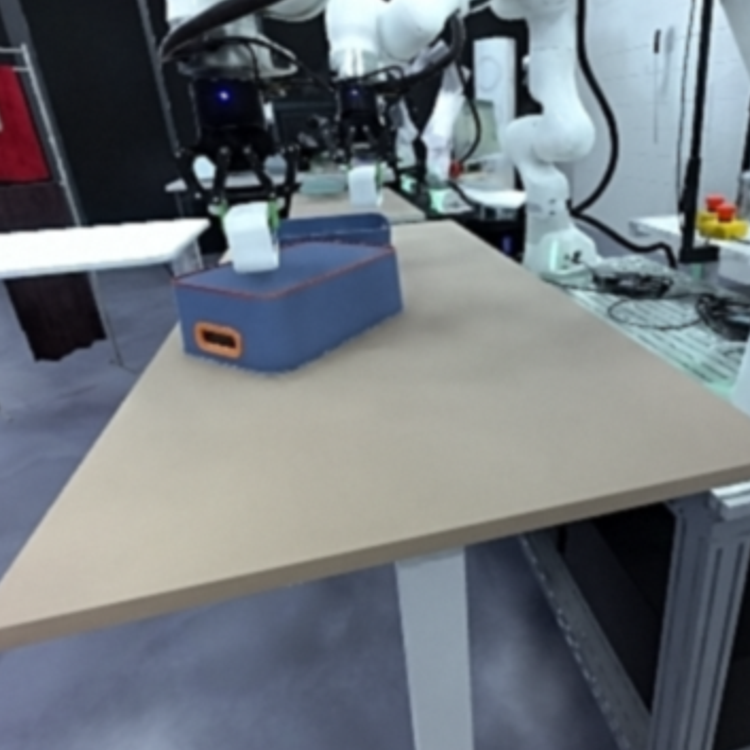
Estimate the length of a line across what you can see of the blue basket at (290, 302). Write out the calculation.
Actual span ≈ 29.4 cm
Edge pixels: (182, 338), (399, 276)
Span in the image = √((399 - 182)² + (338 - 276)²) = 226 px
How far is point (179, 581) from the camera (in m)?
0.332
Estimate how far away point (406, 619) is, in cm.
55.5
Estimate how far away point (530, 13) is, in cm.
118.3
